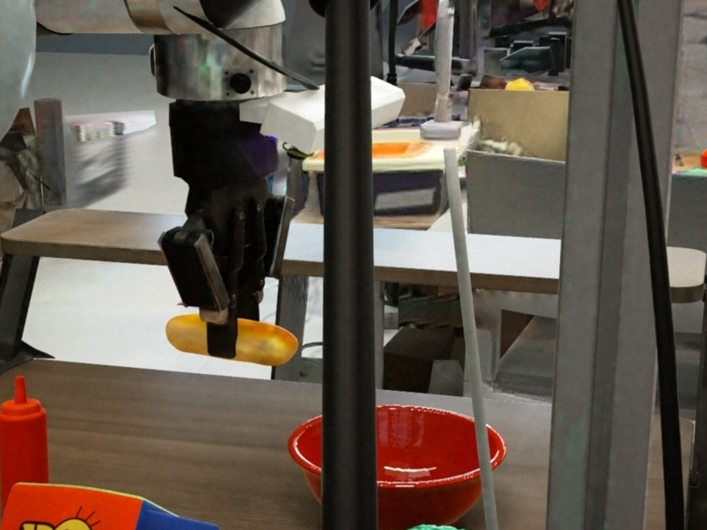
Input: Camera-to-yellow bread roll at (250,342) range, in cm?
Output: around 107.2 centimeters
Input: Pick the nearer of pixel (659,469) and pixel (212,301).
Output: pixel (212,301)
Input: What's the range from the camera to pixel (568,398), in cm?
Output: around 61.6 centimeters
Input: What is the depth separation between pixel (170,20) and pixel (74,375), the farther of the two, in cm?
Output: around 52.9 centimeters
